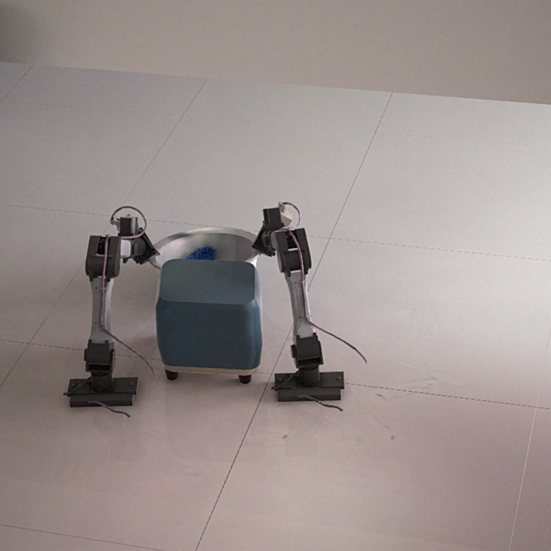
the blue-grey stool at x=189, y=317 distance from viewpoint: 4.31 m
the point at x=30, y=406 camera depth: 4.40 m
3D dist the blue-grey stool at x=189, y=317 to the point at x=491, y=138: 1.87 m
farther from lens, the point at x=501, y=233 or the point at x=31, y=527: the point at x=501, y=233
